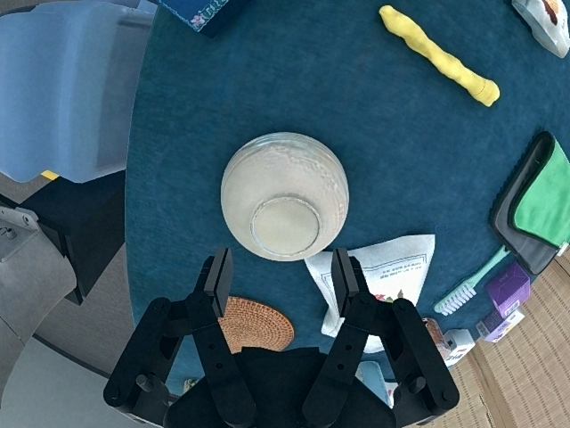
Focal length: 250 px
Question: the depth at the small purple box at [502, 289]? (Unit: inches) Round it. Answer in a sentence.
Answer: The distance from the camera to the small purple box at [502, 289] is 11 in.

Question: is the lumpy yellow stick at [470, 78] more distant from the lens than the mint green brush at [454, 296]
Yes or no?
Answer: no

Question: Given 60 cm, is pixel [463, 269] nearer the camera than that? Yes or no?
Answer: yes

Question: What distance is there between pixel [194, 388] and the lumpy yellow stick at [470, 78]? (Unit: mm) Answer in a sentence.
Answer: The distance separating pixel [194, 388] and the lumpy yellow stick at [470, 78] is roughly 274 mm.

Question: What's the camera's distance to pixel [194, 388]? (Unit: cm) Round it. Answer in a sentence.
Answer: Pixel [194, 388] appears at a camera distance of 7 cm.

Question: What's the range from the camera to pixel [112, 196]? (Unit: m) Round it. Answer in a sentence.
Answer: Looking through the camera, pixel [112, 196] is about 0.37 m away.

